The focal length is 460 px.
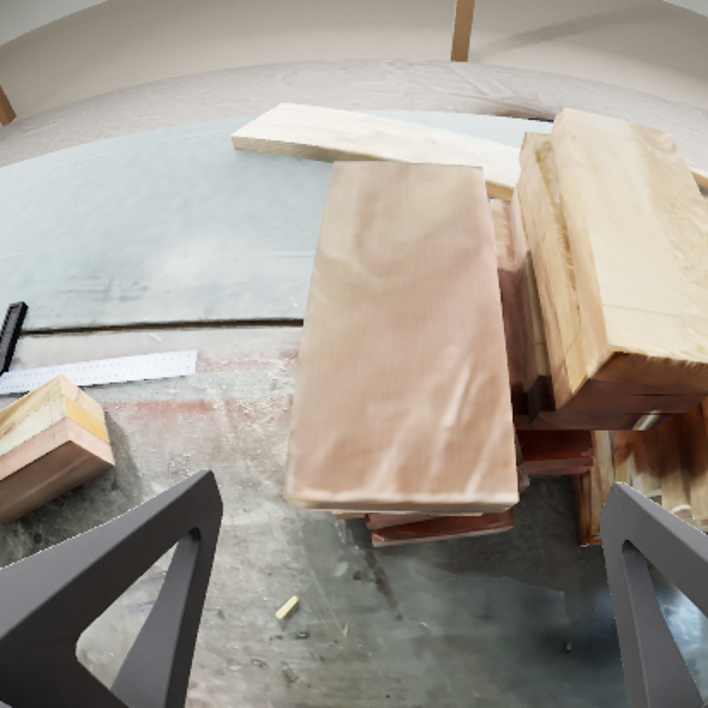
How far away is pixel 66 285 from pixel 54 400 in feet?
0.835

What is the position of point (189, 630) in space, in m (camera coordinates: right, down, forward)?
(-0.041, 0.062, 0.089)

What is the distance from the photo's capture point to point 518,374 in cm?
25.1

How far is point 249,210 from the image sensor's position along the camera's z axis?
57.9 centimetres

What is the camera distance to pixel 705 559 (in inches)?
2.21

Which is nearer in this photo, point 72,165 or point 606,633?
point 606,633

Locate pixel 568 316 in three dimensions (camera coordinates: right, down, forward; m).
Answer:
(0.100, -0.019, 0.199)

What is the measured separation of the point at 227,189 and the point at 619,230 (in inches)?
21.71

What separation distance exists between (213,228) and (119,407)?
0.834 feet

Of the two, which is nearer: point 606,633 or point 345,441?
point 345,441

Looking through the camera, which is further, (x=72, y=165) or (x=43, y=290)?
(x=72, y=165)

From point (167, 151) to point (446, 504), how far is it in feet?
2.432

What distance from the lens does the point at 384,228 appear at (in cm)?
21.4

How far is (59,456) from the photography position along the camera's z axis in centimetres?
36.1

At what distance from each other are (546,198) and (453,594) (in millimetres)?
310

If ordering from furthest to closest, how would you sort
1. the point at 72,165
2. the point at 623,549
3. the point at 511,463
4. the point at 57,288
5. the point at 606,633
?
the point at 72,165 > the point at 57,288 > the point at 606,633 > the point at 511,463 > the point at 623,549

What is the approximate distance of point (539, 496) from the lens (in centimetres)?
37.2

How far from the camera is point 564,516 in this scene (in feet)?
1.179

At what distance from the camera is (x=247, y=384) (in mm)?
453

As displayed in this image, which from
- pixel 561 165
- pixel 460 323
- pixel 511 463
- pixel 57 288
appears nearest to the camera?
pixel 511 463

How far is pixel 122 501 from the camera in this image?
15.87 inches

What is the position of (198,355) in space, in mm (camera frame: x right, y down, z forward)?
(-168, 1, 475)

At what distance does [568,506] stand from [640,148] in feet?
0.997
